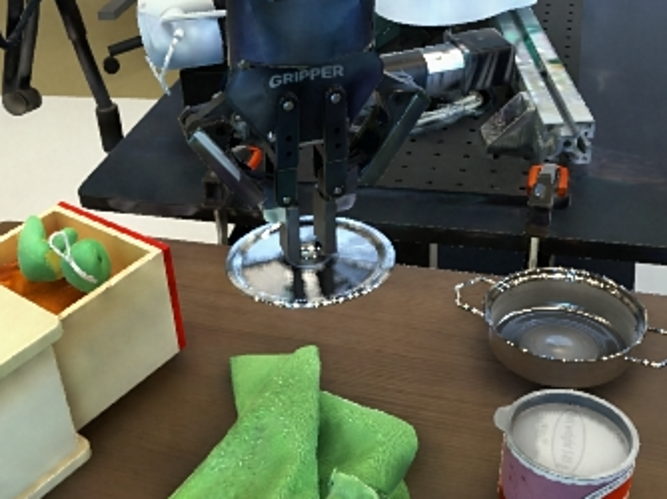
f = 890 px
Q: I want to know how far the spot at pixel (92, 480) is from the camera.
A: 54.6 cm
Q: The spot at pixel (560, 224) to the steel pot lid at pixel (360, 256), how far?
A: 27.7 cm
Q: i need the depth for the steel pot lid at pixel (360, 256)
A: 53.4 cm
